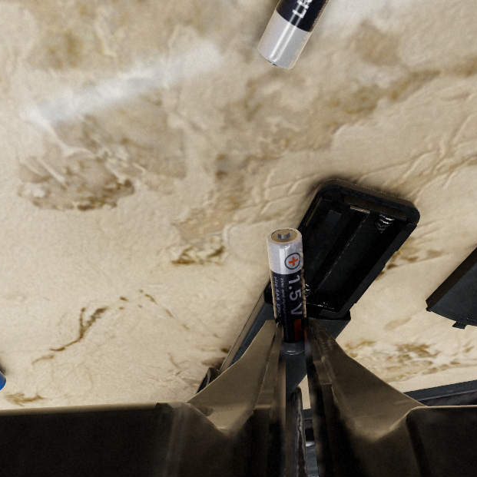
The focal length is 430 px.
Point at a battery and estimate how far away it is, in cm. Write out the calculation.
Location: (291, 285)
Edge pixels: (271, 292), (304, 289)
Size in the image = sqrt((304 - 271)**2 + (292 - 289)**2) = 33 px
Actual size ~ 1.0 cm
Depth = focal length * actual size / size in the image = 430 * 1.0 / 33 = 13.0 cm
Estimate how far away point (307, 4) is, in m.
0.097
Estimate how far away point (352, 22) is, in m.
0.110
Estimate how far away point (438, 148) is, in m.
0.136
